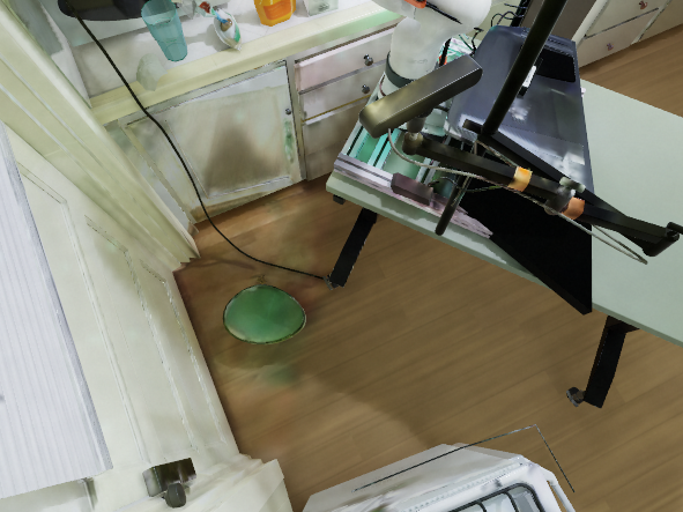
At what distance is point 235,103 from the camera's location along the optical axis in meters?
1.46

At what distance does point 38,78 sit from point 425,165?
2.759 feet

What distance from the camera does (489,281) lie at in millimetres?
2080

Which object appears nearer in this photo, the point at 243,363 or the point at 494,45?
the point at 494,45

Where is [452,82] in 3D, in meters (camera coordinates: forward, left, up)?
(0.605, -0.140, 0.219)

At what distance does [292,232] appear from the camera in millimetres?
2135

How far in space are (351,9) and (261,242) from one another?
1058 millimetres

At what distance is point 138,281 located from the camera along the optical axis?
58.72 inches

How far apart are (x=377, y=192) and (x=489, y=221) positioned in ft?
0.94

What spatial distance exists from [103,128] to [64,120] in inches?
6.26

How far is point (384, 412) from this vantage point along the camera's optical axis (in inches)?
74.94

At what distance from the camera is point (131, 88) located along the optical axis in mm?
1239

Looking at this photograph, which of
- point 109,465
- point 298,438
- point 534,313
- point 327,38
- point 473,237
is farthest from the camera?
point 534,313

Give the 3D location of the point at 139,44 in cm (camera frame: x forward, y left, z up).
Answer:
(132.5, 56.0, 58.6)

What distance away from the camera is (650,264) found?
3.867 feet

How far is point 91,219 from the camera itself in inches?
51.34

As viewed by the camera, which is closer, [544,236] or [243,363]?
[544,236]

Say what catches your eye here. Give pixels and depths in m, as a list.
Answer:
- drawer (604, 39): 2.165 m
- teal plastic cup (169, 42): 1.233 m
